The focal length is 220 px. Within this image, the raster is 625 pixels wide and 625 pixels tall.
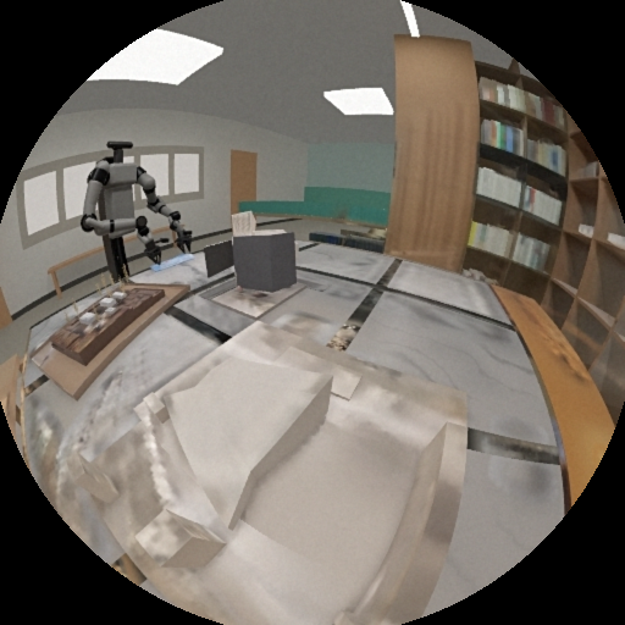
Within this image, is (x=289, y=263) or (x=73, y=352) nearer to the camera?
(x=73, y=352)

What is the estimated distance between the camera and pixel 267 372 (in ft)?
1.182

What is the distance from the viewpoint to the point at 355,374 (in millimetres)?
444

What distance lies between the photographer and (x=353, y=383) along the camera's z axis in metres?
0.420

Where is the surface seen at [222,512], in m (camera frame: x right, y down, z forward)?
(-0.105, 0.235, 0.173)

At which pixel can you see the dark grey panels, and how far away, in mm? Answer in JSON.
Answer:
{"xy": [259, 276], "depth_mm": 740}

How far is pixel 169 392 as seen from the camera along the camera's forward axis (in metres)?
0.365

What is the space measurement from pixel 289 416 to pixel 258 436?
0.052 m

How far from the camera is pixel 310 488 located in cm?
24.3

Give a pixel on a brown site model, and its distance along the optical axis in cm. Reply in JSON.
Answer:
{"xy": [93, 348], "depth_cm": 39.7}

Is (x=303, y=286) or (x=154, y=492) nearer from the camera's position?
(x=154, y=492)

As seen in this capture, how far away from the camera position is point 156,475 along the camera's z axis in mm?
216

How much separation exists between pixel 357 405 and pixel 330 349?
0.558 ft

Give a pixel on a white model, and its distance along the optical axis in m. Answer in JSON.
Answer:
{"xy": [305, 535], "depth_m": 0.181}

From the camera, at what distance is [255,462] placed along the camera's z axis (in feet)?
0.747

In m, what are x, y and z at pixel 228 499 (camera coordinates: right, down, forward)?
(-0.100, 0.223, 0.187)

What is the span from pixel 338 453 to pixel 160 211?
1591mm

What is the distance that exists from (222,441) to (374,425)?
24.6cm

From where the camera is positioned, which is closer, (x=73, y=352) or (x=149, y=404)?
(x=149, y=404)

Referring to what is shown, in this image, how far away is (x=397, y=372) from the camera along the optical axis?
1.499 ft
